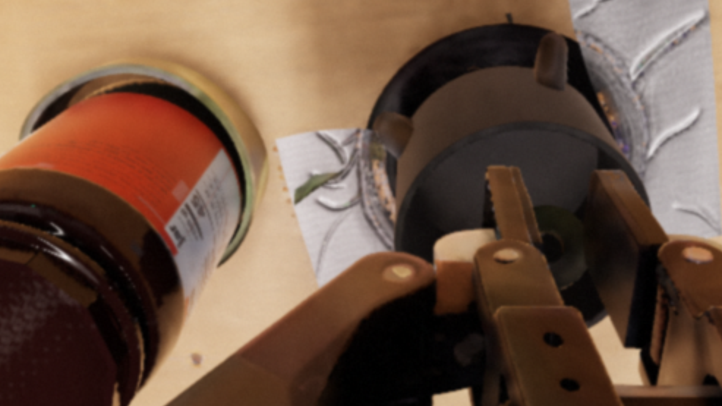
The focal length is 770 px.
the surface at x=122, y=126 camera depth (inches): 9.2
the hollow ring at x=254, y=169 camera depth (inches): 10.8
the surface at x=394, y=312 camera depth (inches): 4.4
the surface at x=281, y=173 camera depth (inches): 11.8
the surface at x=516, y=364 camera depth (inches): 3.6
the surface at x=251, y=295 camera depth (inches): 12.8
